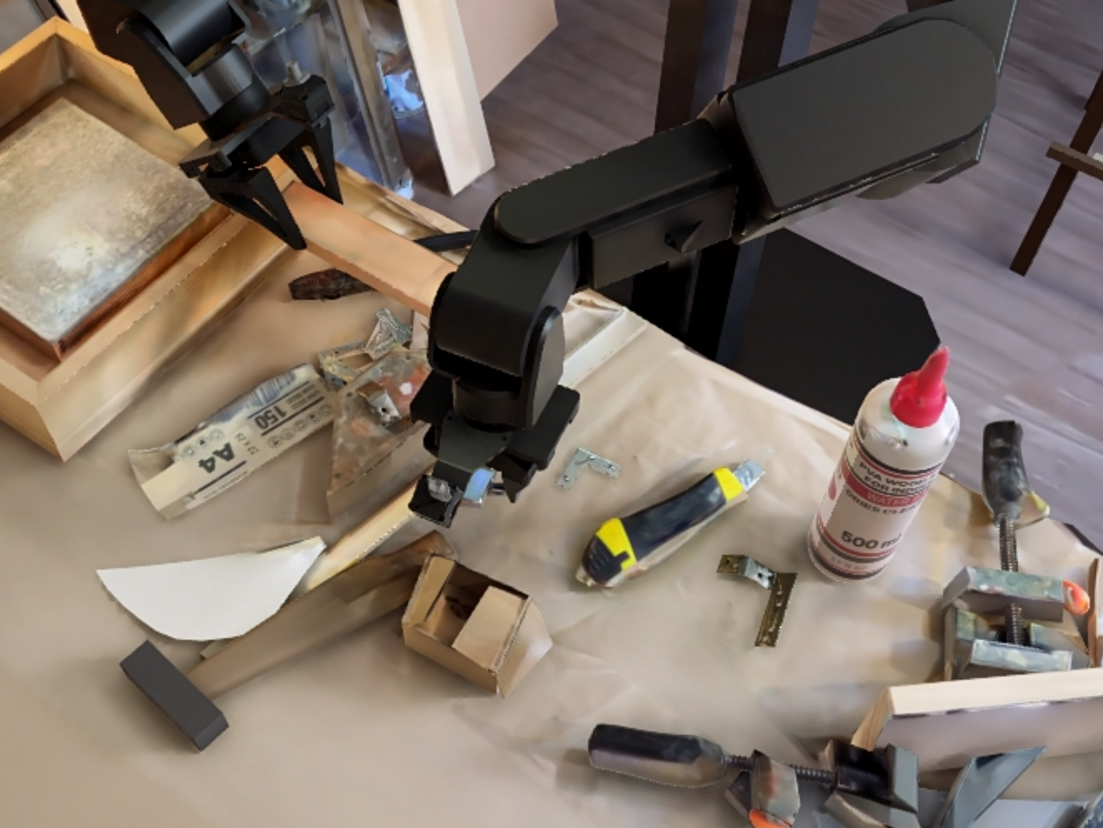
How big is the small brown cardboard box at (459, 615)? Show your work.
True span ≈ 10.1 cm
Edges: (413, 590), (539, 658)
Span in the image = √((539 - 413)² + (658 - 590)²) = 143 px
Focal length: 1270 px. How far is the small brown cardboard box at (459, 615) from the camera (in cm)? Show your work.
Distance from the camera = focal length · true span / span in the image = 1270 · 10.1 / 143 = 89.7 cm
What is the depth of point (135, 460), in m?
0.982
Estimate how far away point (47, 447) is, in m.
0.990
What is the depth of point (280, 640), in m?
0.891
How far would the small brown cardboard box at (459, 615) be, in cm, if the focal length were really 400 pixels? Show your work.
Distance from the camera = focal length · true span / span in the image = 400 · 10.1 / 143 = 28.3 cm
